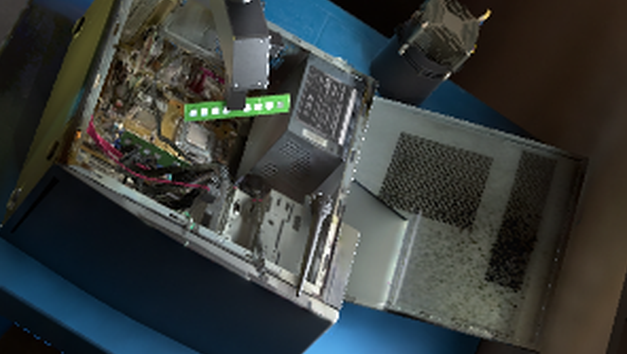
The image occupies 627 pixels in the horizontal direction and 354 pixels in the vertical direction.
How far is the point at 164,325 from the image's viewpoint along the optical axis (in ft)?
10.036

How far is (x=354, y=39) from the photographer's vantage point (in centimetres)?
352.1

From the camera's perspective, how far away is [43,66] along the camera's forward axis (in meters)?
3.208

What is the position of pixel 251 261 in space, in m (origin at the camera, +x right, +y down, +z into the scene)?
(-0.075, 0.101, 2.977)

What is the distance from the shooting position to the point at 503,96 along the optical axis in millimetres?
4021

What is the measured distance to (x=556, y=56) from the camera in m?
3.874

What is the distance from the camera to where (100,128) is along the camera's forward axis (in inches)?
125.34

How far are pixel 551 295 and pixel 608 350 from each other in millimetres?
289

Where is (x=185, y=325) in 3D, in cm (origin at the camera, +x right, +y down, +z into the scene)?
(-15.7, 18.2, 305.1)

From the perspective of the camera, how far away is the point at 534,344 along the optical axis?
3.180 metres

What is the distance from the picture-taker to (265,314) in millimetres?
3006

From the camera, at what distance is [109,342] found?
302.9 cm

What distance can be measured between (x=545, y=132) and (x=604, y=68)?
5.81 inches

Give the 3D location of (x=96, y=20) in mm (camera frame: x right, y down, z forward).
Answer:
(-274, -198, 3143)
